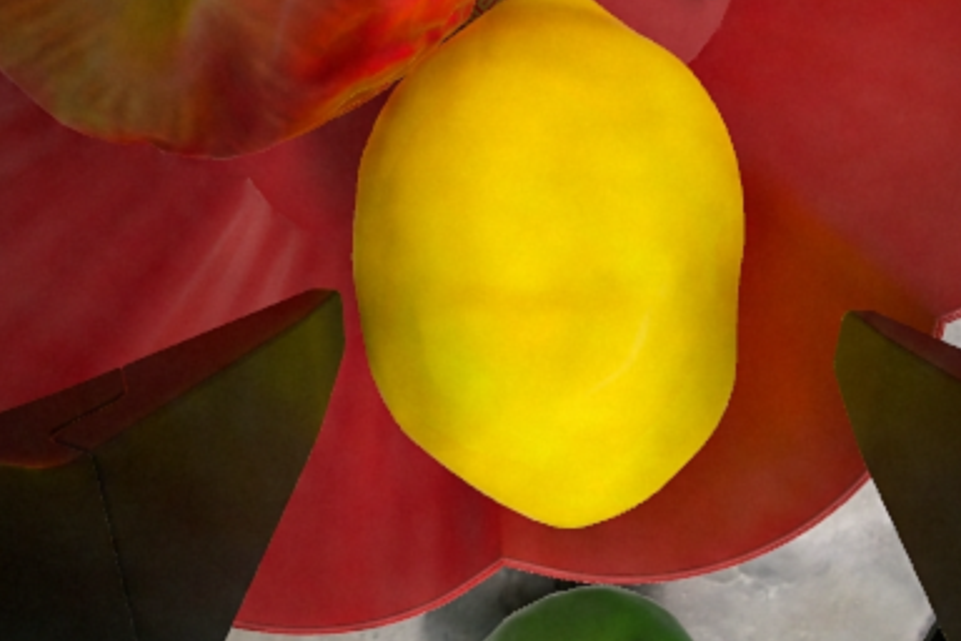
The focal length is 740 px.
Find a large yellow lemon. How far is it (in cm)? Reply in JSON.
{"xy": [606, 234], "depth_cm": 9.8}
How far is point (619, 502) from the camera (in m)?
0.12
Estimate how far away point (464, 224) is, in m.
0.10
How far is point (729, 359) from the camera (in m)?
0.11
